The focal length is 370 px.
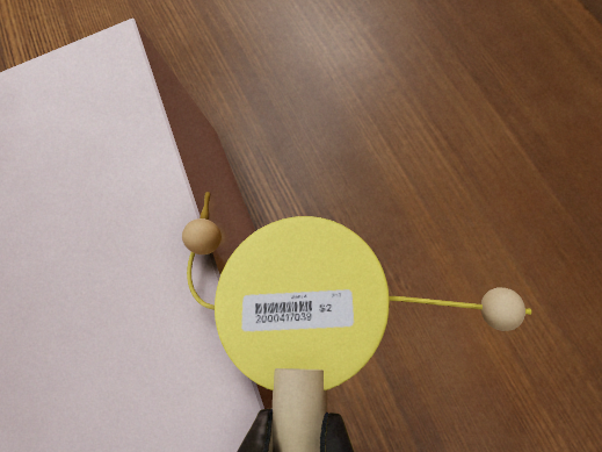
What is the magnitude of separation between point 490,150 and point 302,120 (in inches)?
4.70

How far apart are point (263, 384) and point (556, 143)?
21.8cm

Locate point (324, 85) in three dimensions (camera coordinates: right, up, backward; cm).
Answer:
(1.6, 9.5, -24.6)

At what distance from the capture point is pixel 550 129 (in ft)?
0.697

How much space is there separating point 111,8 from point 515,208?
12.82 inches

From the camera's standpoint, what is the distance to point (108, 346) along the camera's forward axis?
0.391 feet

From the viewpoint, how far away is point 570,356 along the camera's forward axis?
17.7cm

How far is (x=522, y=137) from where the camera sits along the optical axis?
21.4 cm

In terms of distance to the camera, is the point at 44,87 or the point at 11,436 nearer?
the point at 11,436

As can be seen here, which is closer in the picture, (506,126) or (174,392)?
(174,392)

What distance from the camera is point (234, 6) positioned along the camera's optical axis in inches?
10.92

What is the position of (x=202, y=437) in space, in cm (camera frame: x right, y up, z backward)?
(-2.8, -6.1, -10.7)

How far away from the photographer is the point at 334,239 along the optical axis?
10.8cm

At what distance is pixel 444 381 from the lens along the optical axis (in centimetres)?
18.4

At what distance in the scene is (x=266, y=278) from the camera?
0.352 ft

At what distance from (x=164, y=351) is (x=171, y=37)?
24.6 cm

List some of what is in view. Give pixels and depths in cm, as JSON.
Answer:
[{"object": "yellow rattle drum", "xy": [313, 313], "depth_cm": 10.2}]
